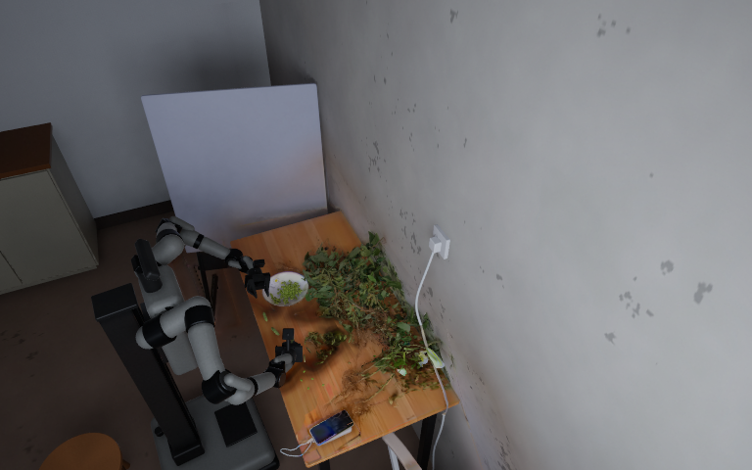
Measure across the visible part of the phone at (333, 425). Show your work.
Physical size ≈ 14.6 cm
Edge pixels: (313, 438), (349, 416)
Apparent size = sqrt((349 - 313)^2 + (438 - 416)^2) = 42 px
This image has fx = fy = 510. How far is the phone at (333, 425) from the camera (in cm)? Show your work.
Depth = focal length * physical size / apparent size = 510 * 14.6 / 42 = 177.3 cm
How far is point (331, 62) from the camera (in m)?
2.21
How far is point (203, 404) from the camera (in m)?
2.49
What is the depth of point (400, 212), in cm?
194.4
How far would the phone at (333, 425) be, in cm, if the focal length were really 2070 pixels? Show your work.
Depth = focal length * physical size / apparent size = 2070 * 14.6 / 42 = 719.6 cm
